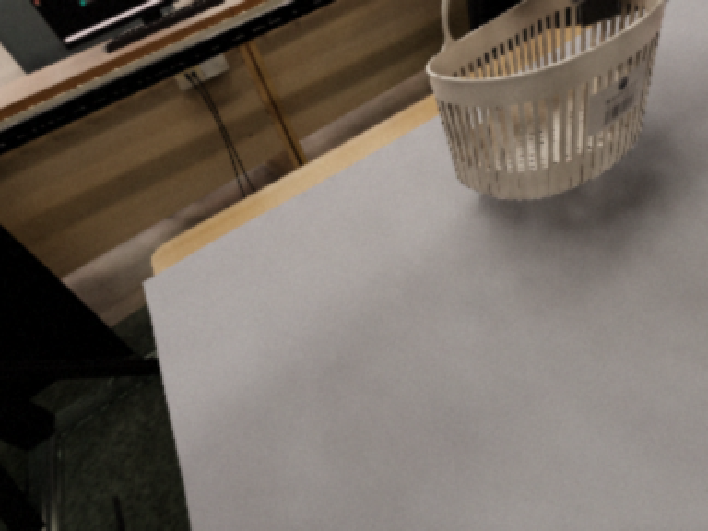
the white slotted basket located at 620,104 range from camera - 24.2 cm
sensor-to-surface at 323,238 distance - 39.3 cm
nearer item, the surface at 207,45 vs the surface at 353,179 - the surface at 353,179
the surface at 616,351 z distance from camera - 22.6 cm
true distance the white slotted basket located at 620,104 to the surface at 117,393 - 143.4 cm
farther one between the surface at 244,102 and the surface at 117,393 - the surface at 244,102
distance camera to the surface at 677,126 - 34.8 cm
true distance the surface at 323,238 to the surface at 616,351 - 26.3 cm
